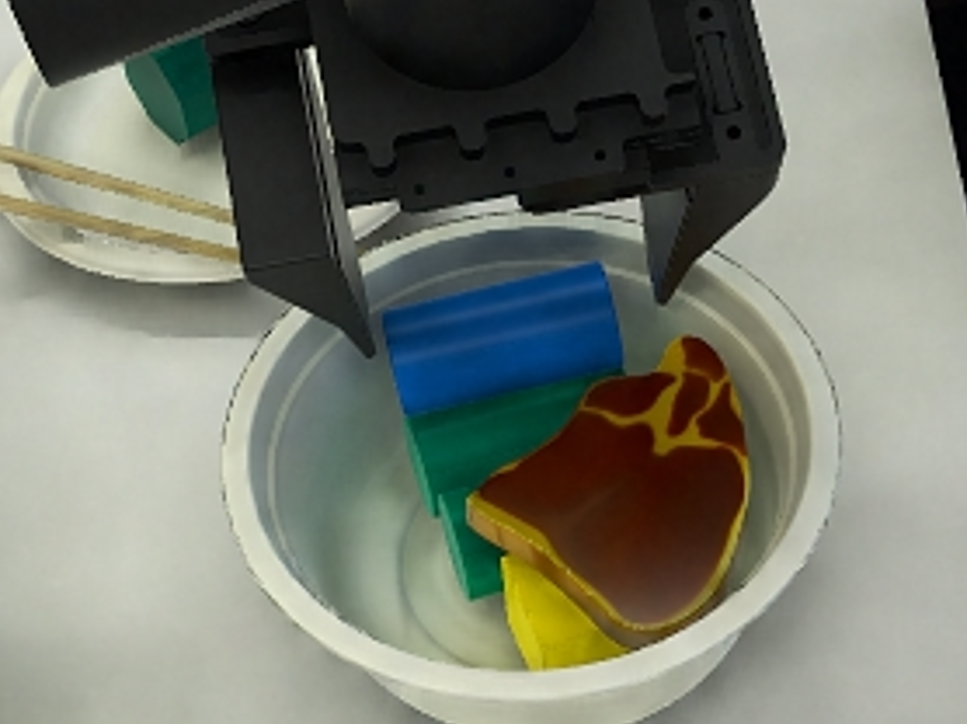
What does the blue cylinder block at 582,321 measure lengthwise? roughly 6.0 centimetres
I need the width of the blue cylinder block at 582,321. roughly 2.9 centimetres
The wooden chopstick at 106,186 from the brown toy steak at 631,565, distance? roughly 22.9 centimetres
